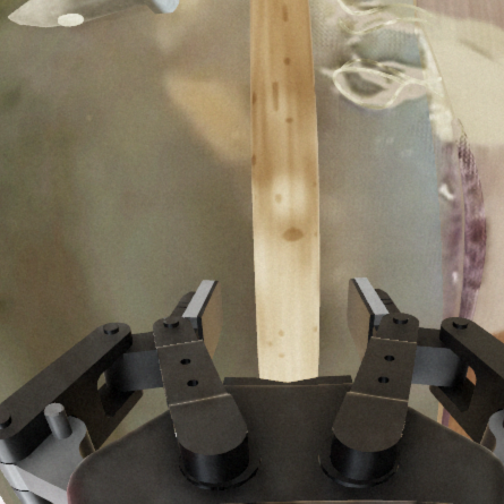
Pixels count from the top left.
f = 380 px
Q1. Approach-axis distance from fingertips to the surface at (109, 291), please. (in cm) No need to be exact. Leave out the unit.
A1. 2

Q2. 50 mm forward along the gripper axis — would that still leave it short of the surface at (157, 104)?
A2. nope

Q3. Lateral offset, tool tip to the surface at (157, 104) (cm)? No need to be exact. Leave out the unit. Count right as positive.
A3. -6

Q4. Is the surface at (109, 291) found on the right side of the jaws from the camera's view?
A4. nope

